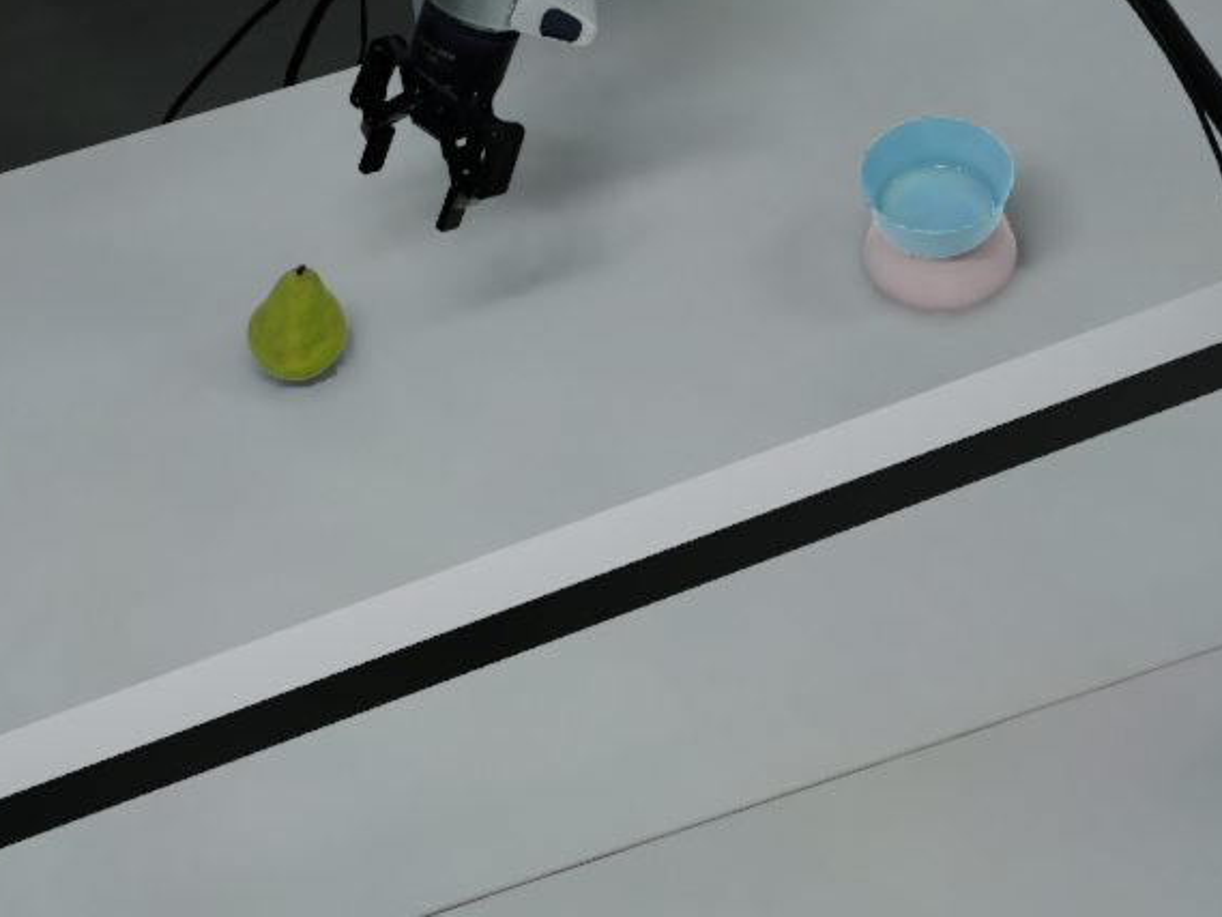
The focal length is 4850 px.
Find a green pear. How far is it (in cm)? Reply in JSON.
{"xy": [303, 323], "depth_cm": 369.8}
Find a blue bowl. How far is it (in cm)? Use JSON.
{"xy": [961, 190], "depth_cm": 376.7}
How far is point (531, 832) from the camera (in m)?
3.475
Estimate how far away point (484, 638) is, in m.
2.032
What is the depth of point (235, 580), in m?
3.627
